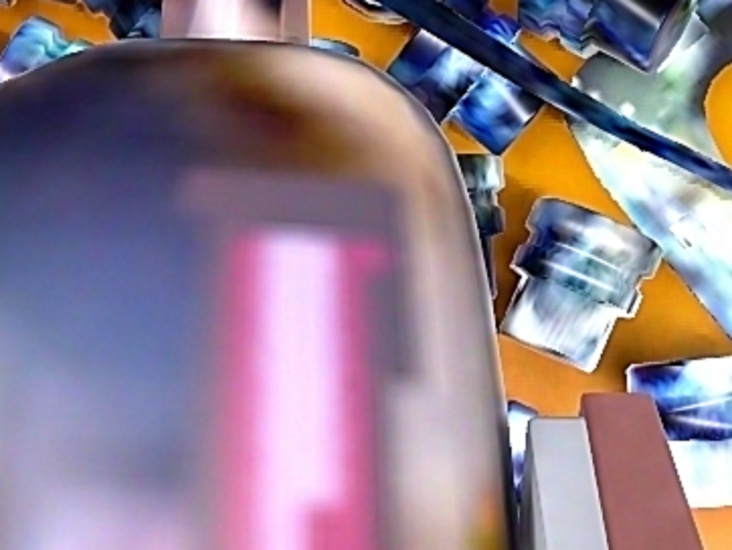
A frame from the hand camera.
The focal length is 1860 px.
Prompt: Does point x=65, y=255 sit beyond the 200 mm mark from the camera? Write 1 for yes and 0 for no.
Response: 0

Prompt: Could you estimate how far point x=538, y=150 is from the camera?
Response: 235 mm

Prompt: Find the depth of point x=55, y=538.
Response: 89 mm

